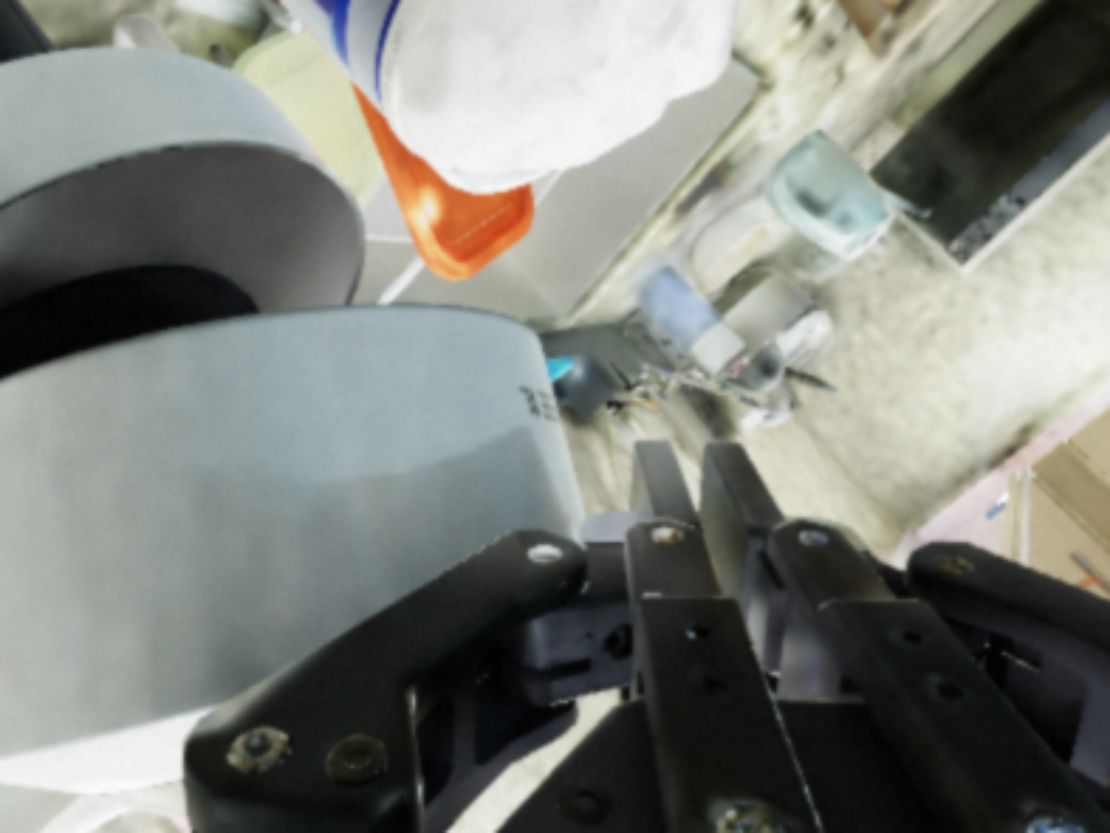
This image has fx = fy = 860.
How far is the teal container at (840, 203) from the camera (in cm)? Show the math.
Actual size ≈ 18.3 cm
Edges: (780, 158), (881, 234)
Size in the image = √((881 − 780)² + (234 − 158)²) = 126 px
Distance from the camera = focal length × actual size / size in the image = 860 × 18.3 / 126 = 124.9 cm
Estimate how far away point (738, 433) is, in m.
1.625
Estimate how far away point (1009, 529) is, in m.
1.151
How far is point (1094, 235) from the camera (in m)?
1.615
